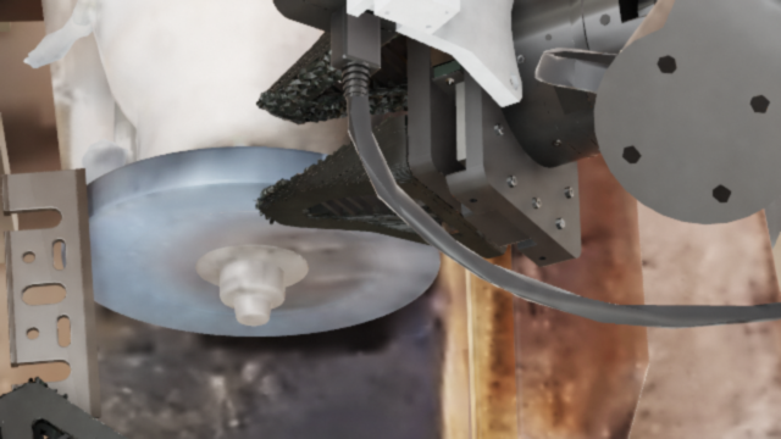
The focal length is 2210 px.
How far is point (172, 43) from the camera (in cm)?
80.6
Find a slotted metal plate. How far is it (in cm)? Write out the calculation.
Location: (42, 271)
Endpoints: (7, 299), (93, 293)
Span in the image = sqrt((93 - 7)^2 + (299 - 293)^2) = 86 px
Actual span ≈ 2.9 cm
Distance from the camera = focal length * actual span / span in the image = 2210 * 2.9 / 86 = 74.5 cm
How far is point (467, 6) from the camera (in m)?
0.653
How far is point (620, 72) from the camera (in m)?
0.583
